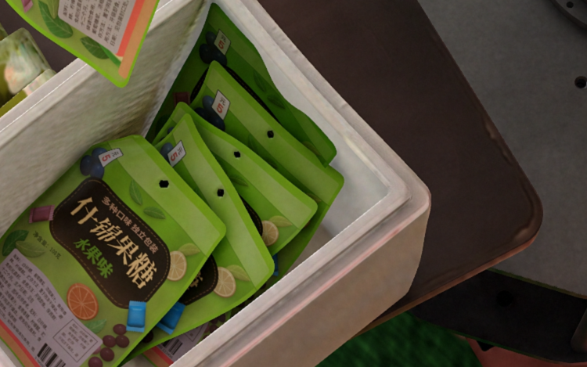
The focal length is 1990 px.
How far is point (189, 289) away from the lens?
127.3 centimetres

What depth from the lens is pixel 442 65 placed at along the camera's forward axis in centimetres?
141.3

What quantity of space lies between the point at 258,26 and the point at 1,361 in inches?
10.17

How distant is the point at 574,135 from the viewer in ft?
5.832

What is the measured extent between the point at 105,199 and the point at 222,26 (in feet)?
0.447

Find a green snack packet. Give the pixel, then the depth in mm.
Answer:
[77,304], 1284 mm

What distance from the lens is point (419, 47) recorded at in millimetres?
1418

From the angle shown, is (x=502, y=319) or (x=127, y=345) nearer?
(x=127, y=345)

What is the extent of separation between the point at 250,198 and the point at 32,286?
6.27 inches

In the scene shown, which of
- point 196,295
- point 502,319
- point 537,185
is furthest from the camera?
point 502,319

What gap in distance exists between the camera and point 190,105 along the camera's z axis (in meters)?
1.293

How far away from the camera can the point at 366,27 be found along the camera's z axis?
4.670 feet

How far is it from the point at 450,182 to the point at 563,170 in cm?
40.5

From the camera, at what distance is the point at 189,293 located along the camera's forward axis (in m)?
1.273

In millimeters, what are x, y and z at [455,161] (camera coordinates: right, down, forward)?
(112, -15, 1388)

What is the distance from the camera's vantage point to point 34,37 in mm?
1419

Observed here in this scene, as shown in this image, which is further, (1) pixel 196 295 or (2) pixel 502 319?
(2) pixel 502 319

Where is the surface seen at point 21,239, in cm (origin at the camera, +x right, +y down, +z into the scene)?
(-17.8, 3.6, 130.0)
